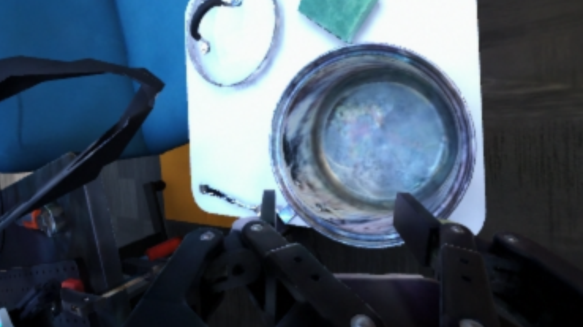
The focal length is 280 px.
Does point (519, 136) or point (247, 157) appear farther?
point (519, 136)

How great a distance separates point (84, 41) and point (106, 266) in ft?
2.053

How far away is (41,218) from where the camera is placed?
1.441 feet

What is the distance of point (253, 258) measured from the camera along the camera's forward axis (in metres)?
0.112

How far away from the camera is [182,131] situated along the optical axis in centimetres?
76.6

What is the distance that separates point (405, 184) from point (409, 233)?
7.40 inches

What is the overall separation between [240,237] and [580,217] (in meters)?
0.970

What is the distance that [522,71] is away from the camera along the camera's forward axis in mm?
737

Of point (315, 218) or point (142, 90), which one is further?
point (315, 218)

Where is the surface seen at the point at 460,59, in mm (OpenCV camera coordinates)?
(171, -107, 283)

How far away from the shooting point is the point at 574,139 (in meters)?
0.712

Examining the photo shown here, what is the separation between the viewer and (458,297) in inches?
3.05

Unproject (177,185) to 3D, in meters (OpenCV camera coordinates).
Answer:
(-0.576, 0.105, 1.444)

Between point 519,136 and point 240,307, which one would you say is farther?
point 240,307

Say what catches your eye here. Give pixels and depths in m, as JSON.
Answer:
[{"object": "green sponge", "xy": [324, 7], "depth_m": 0.322}, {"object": "silver spoon", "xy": [210, 190], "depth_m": 0.470}, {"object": "silver pot", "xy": [376, 135], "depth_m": 0.327}, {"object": "glass pot lid", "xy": [226, 57], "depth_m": 0.391}]

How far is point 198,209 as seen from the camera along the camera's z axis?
1.393 m

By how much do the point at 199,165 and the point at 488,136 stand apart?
77.6 centimetres

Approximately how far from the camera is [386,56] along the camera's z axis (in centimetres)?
23.1
